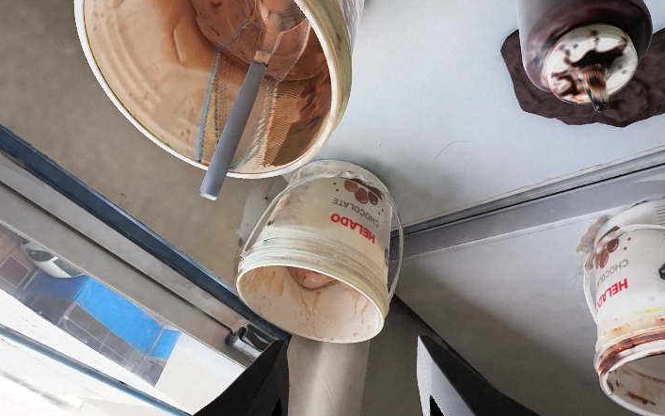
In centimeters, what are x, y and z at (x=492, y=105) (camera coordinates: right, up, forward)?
(17.9, 11.4, 46.9)

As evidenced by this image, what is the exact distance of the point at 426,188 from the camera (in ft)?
1.924

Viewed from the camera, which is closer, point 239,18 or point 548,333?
point 239,18

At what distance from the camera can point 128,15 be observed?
32.8 cm

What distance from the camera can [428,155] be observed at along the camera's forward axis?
542 millimetres

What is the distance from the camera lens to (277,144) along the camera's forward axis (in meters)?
0.375

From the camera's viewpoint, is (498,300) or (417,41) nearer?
(417,41)

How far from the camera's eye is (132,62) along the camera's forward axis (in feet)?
1.122

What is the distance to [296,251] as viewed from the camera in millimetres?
467

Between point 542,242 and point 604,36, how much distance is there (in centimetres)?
44.6

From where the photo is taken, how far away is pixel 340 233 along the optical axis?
0.491 metres

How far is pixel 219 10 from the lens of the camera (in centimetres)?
39.7

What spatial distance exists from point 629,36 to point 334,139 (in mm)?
378

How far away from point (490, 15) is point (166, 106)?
31.6 centimetres

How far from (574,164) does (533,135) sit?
2.62 inches

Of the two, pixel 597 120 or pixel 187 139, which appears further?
pixel 597 120

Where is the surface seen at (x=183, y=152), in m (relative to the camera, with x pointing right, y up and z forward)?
(-0.132, 0.049, 0.362)
